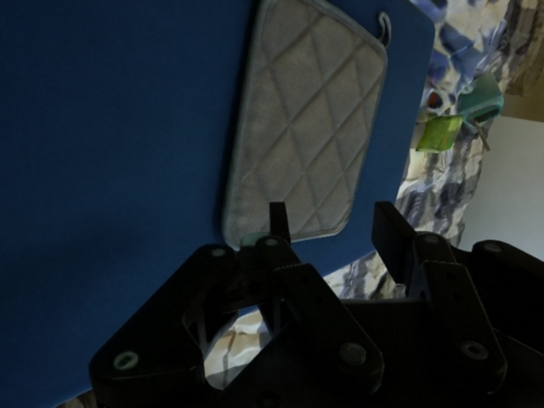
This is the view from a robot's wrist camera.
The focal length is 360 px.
[request] which is nearer, the teal cup at column 478, row 99 or the green box at column 433, row 138
A. the teal cup B. the green box
[reply] B. the green box
[request] what's the real distance pixel column 291, row 75 to the teal cup at column 478, row 99
A. 1.072m B. 0.561m C. 2.050m D. 0.293m
[reply] A. 1.072m
[request] Determine whether pixel column 99, row 110 is positioned farther from the camera than pixel column 172, row 235.
A. No B. Yes
[reply] A. No
[request] How far does the green box at column 433, row 138 sit from pixel column 185, row 267?
A. 0.907m B. 1.570m
[reply] A. 0.907m
[request] Tell me the distance between pixel column 387, row 223 and pixel column 528, row 245.
A. 0.609m B. 1.961m C. 1.093m
[reply] B. 1.961m
[request] Work out which of pixel column 34, row 385 and pixel column 185, row 267 is closer to the camera.
A. pixel column 34, row 385 B. pixel column 185, row 267
[reply] B. pixel column 185, row 267
